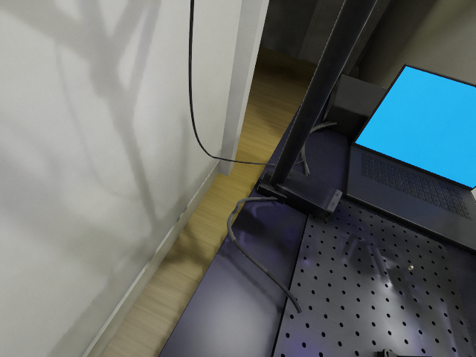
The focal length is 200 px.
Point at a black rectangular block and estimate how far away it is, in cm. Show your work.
Pixel: (304, 197)
Edges: (281, 183), (335, 208)
Span in the image = √((335 - 281)² + (208 - 183)²) = 60 px
True span ≈ 12.4 cm
Distance = focal length · true span / span in the image = 200 · 12.4 / 60 = 41.3 cm
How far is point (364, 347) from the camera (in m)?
0.298
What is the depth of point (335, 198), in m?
0.446
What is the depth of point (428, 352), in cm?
30.7
